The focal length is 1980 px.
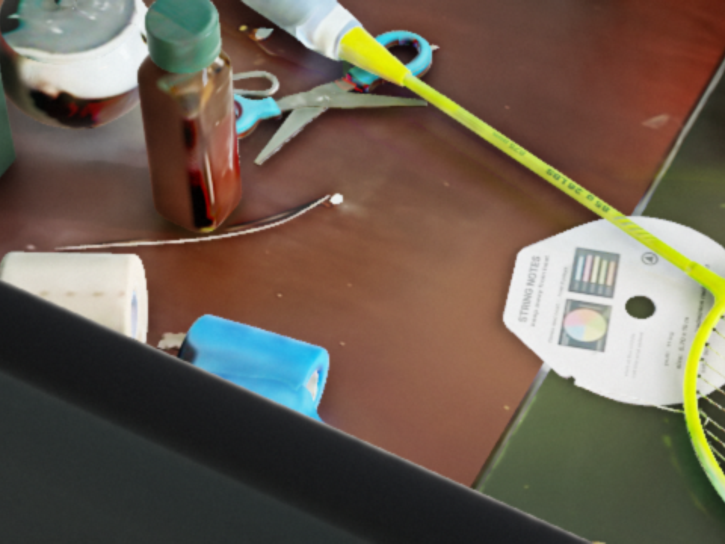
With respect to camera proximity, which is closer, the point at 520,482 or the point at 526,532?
the point at 526,532

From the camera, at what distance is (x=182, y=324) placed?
3.209ft

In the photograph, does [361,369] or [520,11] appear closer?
[361,369]

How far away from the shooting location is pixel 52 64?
3.334 ft

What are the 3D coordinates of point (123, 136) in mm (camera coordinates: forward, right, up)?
(1059, -129, 73)

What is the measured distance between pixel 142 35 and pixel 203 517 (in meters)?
0.626

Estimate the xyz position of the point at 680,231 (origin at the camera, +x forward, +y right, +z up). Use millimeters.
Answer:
(1013, 162, 20)

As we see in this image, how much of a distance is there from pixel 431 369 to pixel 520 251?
0.086 metres

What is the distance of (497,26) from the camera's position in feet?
3.653

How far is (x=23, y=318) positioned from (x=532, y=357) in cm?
54.4

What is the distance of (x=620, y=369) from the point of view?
0.957 metres

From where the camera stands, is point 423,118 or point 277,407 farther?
point 423,118

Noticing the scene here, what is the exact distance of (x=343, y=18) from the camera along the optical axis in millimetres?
1074

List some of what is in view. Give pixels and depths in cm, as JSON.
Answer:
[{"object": "blue handled scissors", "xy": [245, 108], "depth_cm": 106.1}, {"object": "long thin white strip", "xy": [336, 197], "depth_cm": 102.4}, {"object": "brown bottle", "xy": [188, 191], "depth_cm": 98.9}]

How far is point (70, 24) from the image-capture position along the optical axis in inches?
40.40

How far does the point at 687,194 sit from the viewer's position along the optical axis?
3.390ft

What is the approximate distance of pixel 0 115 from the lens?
3.334 ft

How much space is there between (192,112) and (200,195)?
59 millimetres
